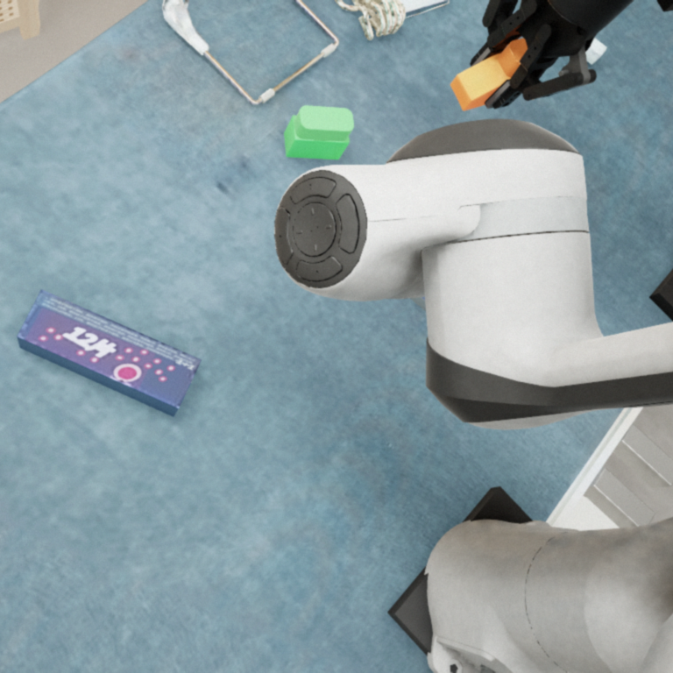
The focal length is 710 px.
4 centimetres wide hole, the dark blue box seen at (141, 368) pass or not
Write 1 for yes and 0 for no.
0
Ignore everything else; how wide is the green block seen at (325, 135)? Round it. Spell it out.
eight centimetres
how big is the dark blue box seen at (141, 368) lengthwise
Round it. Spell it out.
sixteen centimetres
